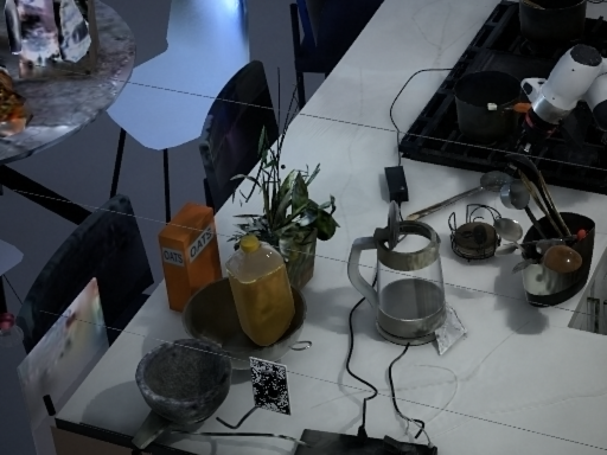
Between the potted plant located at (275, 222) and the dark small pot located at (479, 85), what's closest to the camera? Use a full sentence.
In this photo, of the potted plant located at (275, 222) and the dark small pot located at (479, 85), the one closer to the camera is the potted plant.

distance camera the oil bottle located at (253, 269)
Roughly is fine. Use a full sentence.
The photo places the oil bottle located at (253, 269) at a depth of 3.8 meters.

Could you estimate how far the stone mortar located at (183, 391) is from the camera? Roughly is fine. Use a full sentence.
The distance between the lens and the stone mortar located at (183, 391) is 3.7 meters.

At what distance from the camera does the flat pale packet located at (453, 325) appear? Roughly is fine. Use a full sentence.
The scene depth at the flat pale packet located at (453, 325) is 3.9 meters.

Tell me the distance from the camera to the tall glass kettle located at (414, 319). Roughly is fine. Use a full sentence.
From where the picture was taken, the tall glass kettle located at (414, 319) is about 3.8 meters away.

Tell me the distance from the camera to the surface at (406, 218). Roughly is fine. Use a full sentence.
The distance between the lens and the surface at (406, 218) is 4.2 meters.

